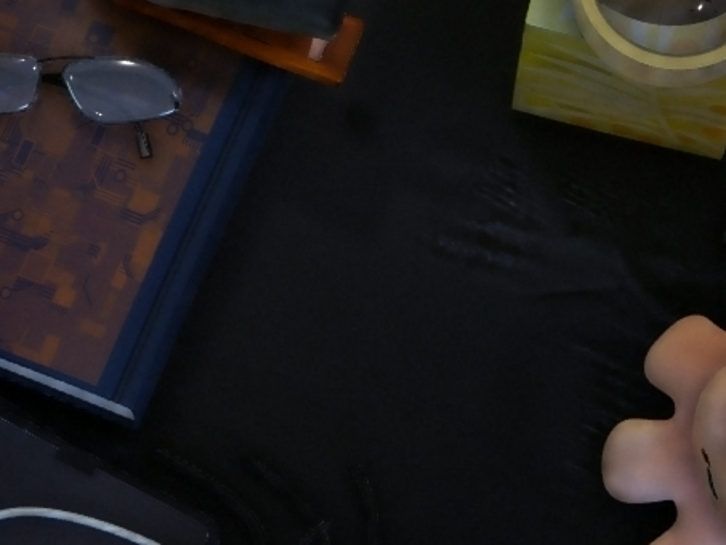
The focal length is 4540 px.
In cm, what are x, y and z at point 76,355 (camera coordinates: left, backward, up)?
(13.8, -218.7, -4.0)

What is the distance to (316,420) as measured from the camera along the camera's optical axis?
2.233m

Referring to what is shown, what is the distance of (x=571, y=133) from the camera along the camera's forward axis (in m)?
2.277

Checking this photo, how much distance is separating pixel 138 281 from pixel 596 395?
0.235m

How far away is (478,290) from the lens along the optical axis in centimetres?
225.3

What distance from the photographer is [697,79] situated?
2.139m

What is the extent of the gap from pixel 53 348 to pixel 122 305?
1.55 inches

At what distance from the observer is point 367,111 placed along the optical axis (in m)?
2.277

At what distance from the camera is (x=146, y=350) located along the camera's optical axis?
218.8cm

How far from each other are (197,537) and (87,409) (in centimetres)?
8.3

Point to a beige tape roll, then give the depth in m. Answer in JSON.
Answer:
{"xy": [624, 60], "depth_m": 2.130}

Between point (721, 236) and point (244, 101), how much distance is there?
249mm

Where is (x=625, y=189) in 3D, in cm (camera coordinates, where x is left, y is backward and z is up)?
(-13.1, -226.9, 4.1)

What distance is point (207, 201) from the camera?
7.249ft

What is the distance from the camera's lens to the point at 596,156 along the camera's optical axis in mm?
2274

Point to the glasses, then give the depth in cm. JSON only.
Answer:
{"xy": [148, 93], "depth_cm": 220.4}
